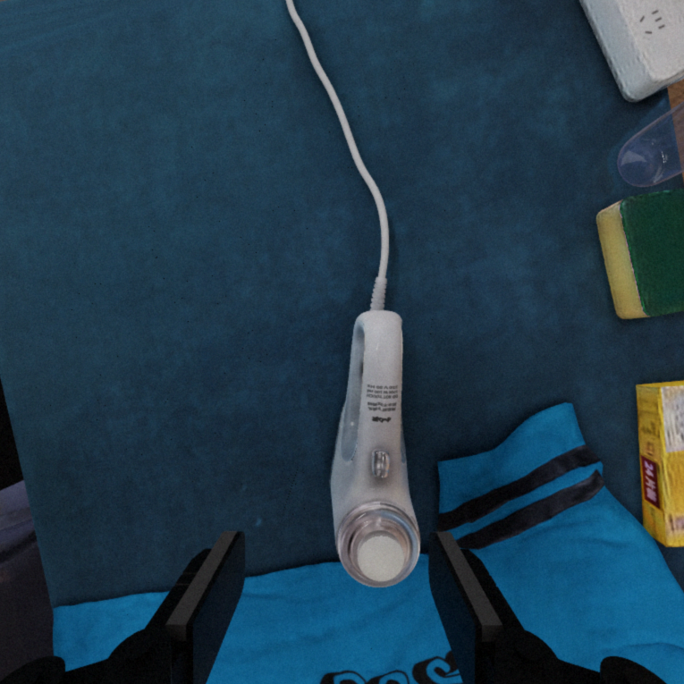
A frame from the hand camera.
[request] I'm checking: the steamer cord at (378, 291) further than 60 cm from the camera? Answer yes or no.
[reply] No.
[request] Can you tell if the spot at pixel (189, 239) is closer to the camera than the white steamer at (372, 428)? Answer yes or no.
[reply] No.
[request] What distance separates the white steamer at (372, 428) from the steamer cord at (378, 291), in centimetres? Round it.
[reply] 11
